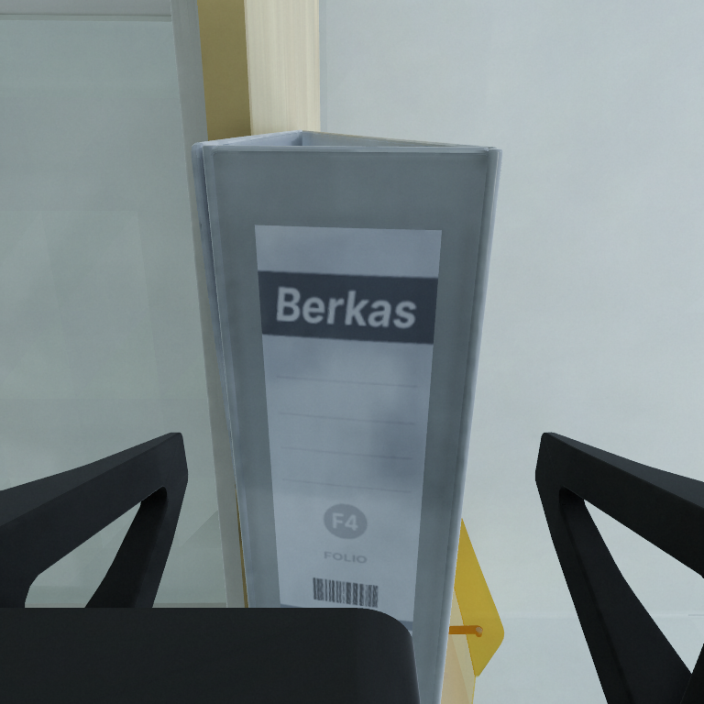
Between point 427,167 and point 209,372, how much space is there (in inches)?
10.35

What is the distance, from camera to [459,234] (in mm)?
127

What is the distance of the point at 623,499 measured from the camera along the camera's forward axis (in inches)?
3.65

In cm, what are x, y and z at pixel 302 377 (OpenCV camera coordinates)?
(-1.4, 0.7, 14.8)

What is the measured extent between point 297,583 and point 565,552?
99mm

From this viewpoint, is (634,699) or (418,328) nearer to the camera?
(634,699)

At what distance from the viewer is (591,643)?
0.10 metres

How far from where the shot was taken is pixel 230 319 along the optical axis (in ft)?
0.48

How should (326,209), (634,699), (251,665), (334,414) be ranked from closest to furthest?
1. (251,665)
2. (634,699)
3. (326,209)
4. (334,414)

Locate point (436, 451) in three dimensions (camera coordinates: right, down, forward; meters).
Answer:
(0.025, 0.029, 0.152)

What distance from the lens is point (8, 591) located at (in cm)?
6.8

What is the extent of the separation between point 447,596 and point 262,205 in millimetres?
136

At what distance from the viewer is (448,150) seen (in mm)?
120

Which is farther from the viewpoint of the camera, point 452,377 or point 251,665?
point 452,377

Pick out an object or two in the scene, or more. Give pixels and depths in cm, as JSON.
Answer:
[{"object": "grey lever arch binder", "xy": [381, 265], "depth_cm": 13.2}]

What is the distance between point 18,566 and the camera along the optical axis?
0.07 metres

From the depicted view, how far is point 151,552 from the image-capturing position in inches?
4.39

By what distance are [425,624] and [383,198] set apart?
14.3 cm
